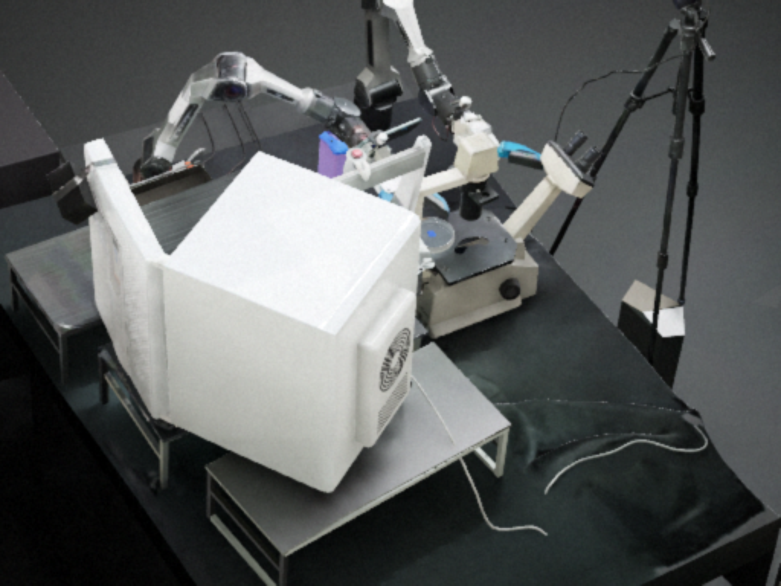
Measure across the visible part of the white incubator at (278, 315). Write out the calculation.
Actual size: about 65.6 cm
Edge pixels: (91, 241), (411, 368)
Size in pixels = sqrt((411 - 91)^2 + (368 - 241)^2) = 344 px
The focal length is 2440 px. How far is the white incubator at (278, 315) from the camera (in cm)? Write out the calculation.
Distance from the camera = focal length * actual size / size in pixels = 2440 * 65.6 / 344 = 465.3 cm
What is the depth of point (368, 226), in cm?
438.2
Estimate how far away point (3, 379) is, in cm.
588.2
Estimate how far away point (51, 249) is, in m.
4.960
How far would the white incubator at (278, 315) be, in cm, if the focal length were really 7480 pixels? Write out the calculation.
Distance from the camera = focal length * actual size / size in pixels = 7480 * 65.6 / 344 = 1426.4 cm
